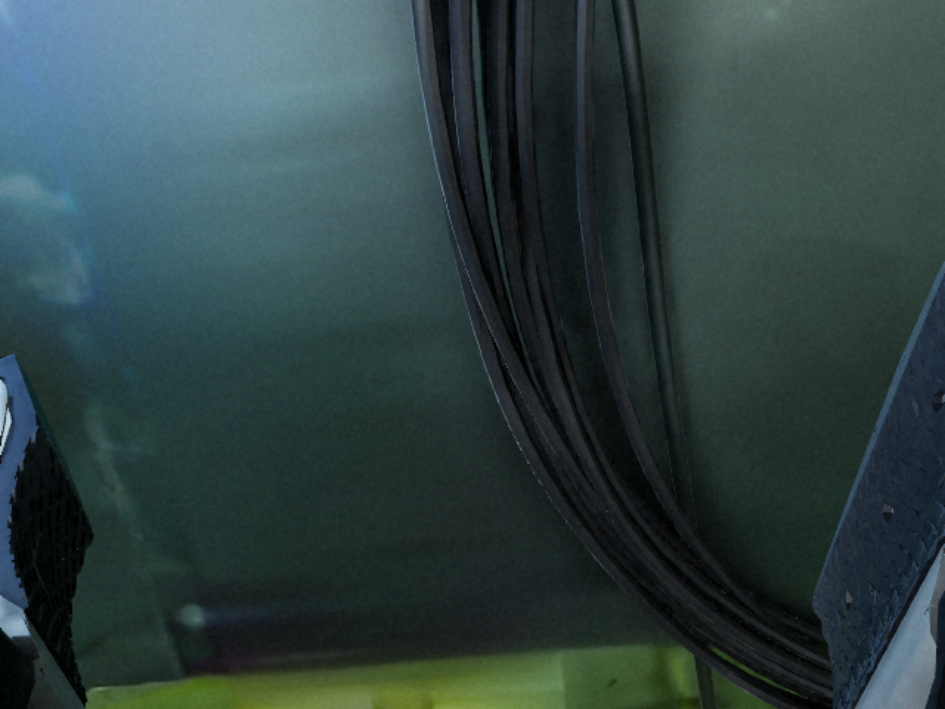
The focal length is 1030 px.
depth of the spot at pixel (386, 93) (mm):
192
lateral correction for the spot at pixel (386, 93) (mm; use signs: + is right):
-14
hand lateral shift for the spot at pixel (270, 8) (mm; count right as positive):
-33
distance, fingertips to the spot at pixel (582, 378) (mm):
97
